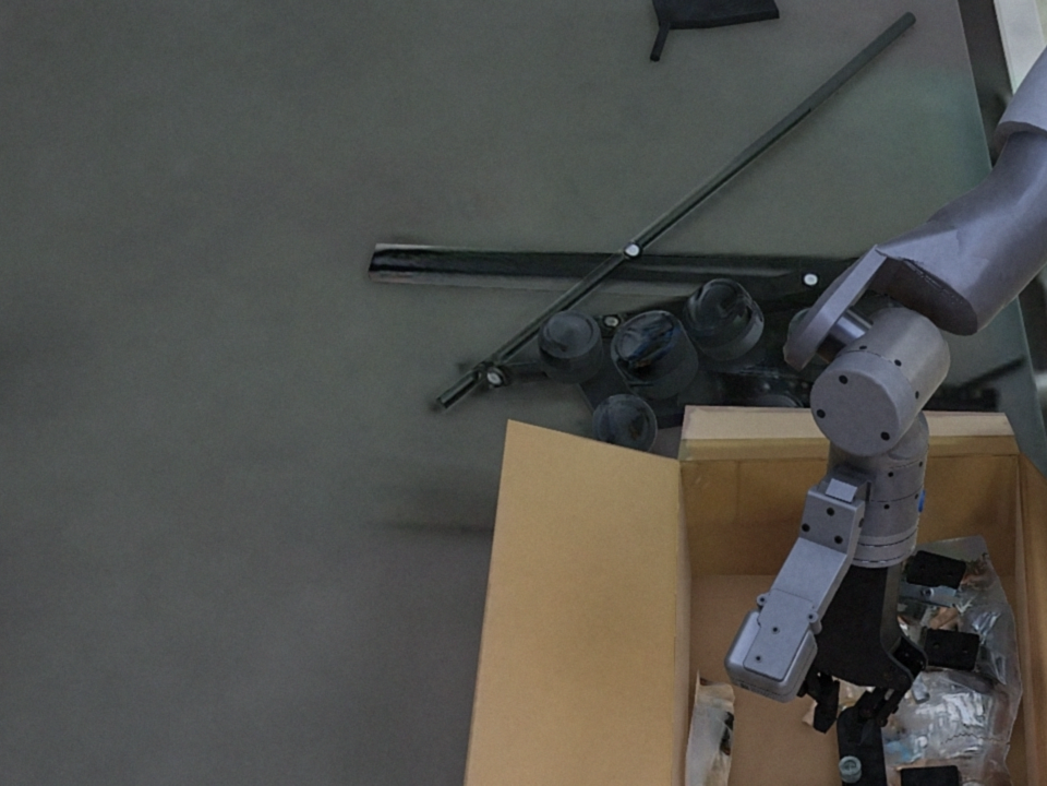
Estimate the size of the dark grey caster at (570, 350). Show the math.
Actual size ≈ 5.6 cm
Edge pixels: (564, 311), (576, 384)
Apparent size = sqrt((576 - 564)^2 + (384 - 311)^2) = 74 px
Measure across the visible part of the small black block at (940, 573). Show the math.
Actual size ≈ 3.7 cm
Edge pixels: (910, 565), (961, 579)
Apparent size = sqrt((961 - 910)^2 + (579 - 565)^2) = 53 px
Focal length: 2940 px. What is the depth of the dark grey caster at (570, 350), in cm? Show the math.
Distance = focal length * actual size / apparent size = 2940 * 5.6 / 74 = 222.5 cm
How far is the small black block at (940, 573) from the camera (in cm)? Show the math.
Distance = focal length * actual size / apparent size = 2940 * 3.7 / 53 = 205.2 cm
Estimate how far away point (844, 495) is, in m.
1.677
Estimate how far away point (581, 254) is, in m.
2.322
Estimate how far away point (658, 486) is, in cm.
200.2
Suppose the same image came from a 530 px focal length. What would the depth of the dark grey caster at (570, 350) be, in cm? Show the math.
Distance = focal length * actual size / apparent size = 530 * 5.6 / 74 = 40.1 cm
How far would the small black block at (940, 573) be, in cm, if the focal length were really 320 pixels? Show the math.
Distance = focal length * actual size / apparent size = 320 * 3.7 / 53 = 22.3 cm
